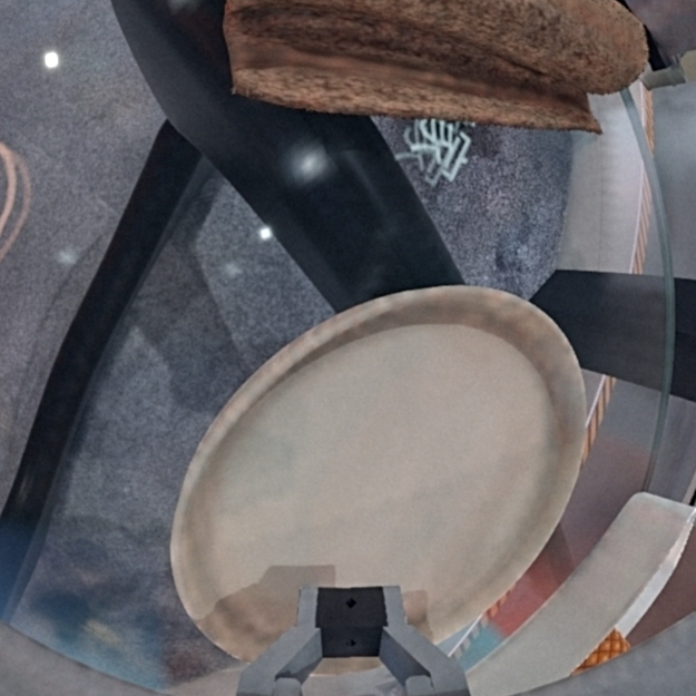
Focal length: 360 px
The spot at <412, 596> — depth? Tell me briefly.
Around 15.8 cm.
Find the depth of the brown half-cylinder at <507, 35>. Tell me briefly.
Depth: 8.8 cm.
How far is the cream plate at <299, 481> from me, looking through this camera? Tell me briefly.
Its depth is about 11.9 cm.
